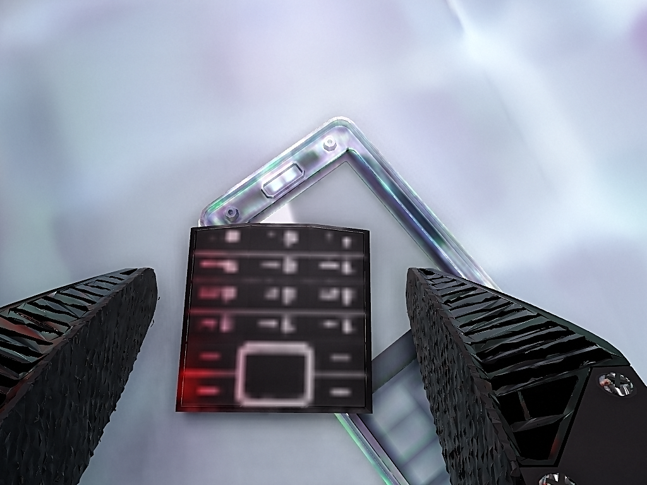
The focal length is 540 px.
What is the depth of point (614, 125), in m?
0.17
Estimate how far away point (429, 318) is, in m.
0.11
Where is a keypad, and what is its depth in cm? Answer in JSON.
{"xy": [272, 292], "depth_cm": 14.3}
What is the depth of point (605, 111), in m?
0.17
